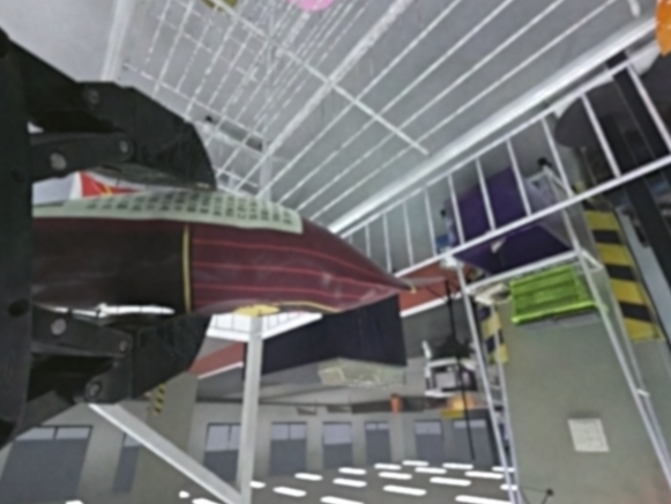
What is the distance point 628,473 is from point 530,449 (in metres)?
0.36

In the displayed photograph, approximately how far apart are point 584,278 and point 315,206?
126.8cm

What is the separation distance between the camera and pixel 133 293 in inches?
5.69

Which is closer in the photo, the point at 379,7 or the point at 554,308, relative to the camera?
the point at 379,7

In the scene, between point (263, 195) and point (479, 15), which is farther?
point (479, 15)

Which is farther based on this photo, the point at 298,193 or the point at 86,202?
the point at 298,193

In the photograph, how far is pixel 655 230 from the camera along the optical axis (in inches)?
42.81

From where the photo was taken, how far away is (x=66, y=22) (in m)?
1.06

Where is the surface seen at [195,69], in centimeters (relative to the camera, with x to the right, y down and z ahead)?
(-45.6, -59.1, 118.8)

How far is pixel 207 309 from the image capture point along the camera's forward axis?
6.41 inches

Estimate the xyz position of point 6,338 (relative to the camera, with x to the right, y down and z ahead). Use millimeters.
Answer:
(-60, 16, 65)

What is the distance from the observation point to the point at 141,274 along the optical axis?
0.14 m

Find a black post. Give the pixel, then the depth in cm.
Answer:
(664, 249), 105.7 cm

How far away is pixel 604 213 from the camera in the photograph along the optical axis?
1.47 m

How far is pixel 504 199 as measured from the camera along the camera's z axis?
1.42 meters

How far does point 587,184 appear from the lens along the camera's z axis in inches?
54.86

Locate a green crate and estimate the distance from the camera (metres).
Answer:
[556, 302], 1.405 metres

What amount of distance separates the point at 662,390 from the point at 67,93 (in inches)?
71.25

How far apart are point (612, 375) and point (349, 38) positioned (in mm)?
1612
